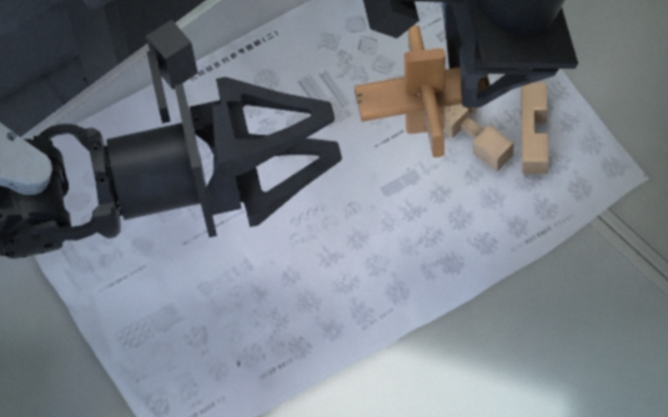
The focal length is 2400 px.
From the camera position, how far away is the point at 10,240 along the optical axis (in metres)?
1.61

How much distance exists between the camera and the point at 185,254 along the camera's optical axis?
5.915ft

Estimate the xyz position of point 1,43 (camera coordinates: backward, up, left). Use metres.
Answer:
(-2.384, 0.165, 0.330)

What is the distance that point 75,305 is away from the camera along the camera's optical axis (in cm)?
178.6

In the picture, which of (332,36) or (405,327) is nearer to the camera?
(405,327)

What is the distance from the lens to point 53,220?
1.61 metres

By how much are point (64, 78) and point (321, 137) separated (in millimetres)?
684

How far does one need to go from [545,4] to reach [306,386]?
36.4cm

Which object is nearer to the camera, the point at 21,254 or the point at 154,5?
the point at 21,254

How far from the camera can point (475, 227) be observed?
180.2 cm

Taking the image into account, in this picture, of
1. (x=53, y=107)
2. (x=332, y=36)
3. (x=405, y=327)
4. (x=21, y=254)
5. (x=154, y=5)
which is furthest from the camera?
(x=53, y=107)

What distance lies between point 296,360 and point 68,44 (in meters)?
0.79

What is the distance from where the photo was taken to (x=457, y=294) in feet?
5.83

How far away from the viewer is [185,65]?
1.68m

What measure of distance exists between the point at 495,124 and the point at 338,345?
220 millimetres

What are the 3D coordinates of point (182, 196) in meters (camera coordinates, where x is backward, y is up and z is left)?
(-1.622, 0.008, 0.102)

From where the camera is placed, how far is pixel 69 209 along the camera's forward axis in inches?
71.82
